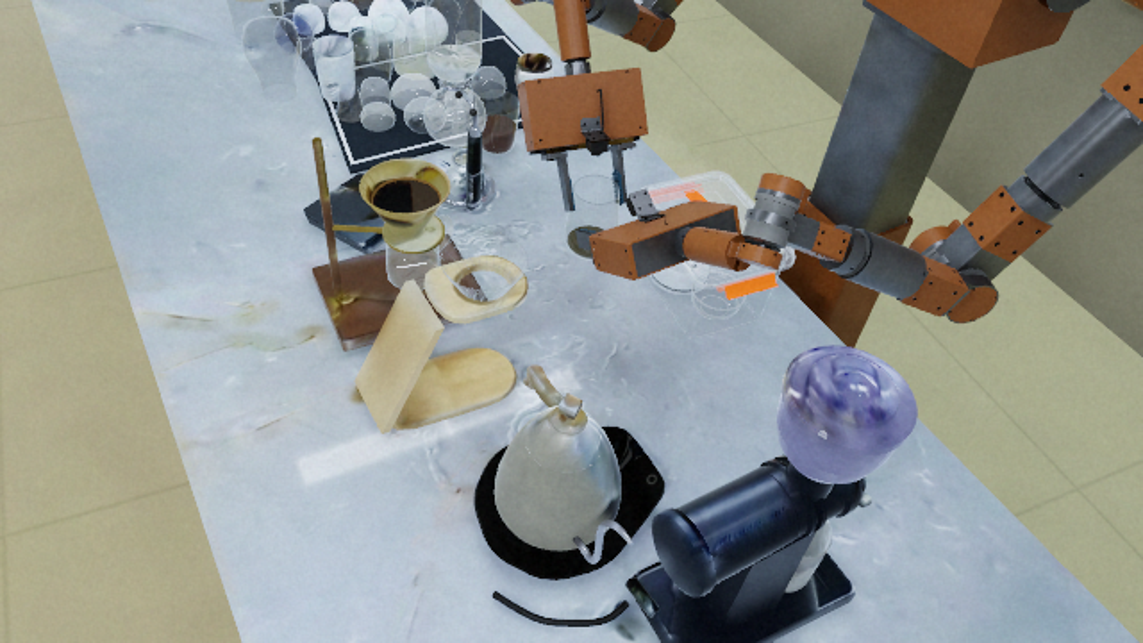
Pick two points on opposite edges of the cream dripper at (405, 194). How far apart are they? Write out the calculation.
Actual span ≈ 12.3 cm
Edges: (405, 159), (405, 251)
Span in pixels = 251 − 159 = 92 px
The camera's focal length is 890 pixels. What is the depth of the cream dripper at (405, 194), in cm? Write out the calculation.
Depth = focal length × actual span ÷ span in pixels = 890 × 12.3 ÷ 92 = 119.0 cm
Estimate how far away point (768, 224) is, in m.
0.900
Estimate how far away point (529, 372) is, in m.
1.027
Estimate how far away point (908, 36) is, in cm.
122.2
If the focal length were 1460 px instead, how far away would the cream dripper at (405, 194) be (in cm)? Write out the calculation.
Depth = focal length × actual span ÷ span in pixels = 1460 × 12.3 ÷ 92 = 195.2 cm
